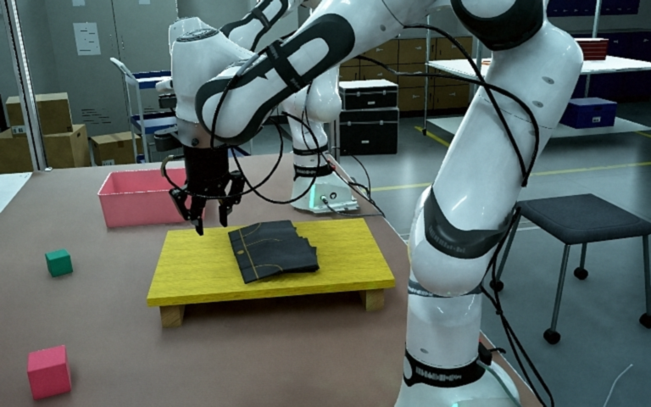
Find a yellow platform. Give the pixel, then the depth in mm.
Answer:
[203,275], 1280 mm

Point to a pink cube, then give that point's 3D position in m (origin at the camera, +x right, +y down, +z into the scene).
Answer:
(57, 370), at (-0.476, 0.297, 1.027)

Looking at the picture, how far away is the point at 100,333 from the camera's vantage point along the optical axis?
4.028ft

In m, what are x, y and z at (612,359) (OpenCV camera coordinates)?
(1.171, 0.635, 2.363)

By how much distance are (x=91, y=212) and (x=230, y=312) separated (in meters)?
0.848

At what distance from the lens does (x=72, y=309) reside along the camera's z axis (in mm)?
1321

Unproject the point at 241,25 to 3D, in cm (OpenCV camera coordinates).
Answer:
(-20.7, -43.7, 141.8)

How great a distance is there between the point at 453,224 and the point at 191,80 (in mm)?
450

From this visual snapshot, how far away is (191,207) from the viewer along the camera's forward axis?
1.038 m

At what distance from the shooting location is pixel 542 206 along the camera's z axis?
2.634 m

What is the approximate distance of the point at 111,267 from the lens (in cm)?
152.1

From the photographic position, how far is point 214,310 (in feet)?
4.290

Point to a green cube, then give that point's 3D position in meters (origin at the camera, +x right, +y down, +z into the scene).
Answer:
(61, 266), at (-0.672, 0.161, 1.474)

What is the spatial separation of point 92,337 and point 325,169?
2.897 ft

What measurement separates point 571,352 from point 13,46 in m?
2.512

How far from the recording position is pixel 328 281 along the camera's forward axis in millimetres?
1249

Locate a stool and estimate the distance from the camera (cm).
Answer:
[575,218], 249.4 cm

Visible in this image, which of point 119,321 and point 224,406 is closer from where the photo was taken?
point 224,406

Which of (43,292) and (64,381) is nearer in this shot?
(64,381)

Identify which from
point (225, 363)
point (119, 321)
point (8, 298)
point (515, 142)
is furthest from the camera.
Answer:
point (8, 298)

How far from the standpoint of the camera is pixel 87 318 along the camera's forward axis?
128.6 cm

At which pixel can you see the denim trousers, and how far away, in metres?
(256, 253), 1.347 metres
